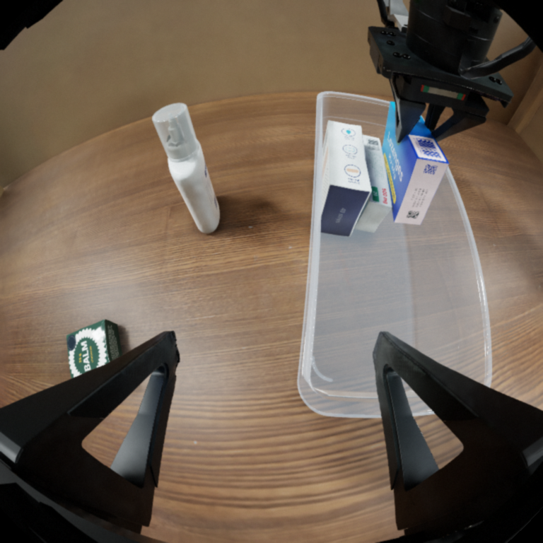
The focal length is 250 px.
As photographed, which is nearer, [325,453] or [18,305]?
[325,453]

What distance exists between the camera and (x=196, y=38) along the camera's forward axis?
0.28 m

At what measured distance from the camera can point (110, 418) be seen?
189mm

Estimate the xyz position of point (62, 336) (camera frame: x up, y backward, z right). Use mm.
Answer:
(-81, -225, -261)

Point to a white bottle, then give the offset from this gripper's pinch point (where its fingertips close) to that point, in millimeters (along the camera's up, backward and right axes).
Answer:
(196, 195), offset (100, -115, -69)

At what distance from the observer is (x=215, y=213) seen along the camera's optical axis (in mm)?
260

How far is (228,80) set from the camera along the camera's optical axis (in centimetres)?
37.3

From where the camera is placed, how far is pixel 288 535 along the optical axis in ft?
0.45

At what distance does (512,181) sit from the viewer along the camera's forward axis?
317mm

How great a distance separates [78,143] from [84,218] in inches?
11.61

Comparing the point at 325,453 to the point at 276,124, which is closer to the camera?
the point at 325,453

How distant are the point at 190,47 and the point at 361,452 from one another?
61.7cm

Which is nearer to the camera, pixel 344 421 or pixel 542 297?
pixel 344 421

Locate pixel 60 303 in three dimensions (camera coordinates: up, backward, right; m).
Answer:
(-0.043, -0.243, -0.279)

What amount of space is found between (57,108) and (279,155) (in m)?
0.50

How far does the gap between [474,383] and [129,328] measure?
277 mm

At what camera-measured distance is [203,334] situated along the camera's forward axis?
0.23 metres

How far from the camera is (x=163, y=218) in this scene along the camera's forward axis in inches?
11.29
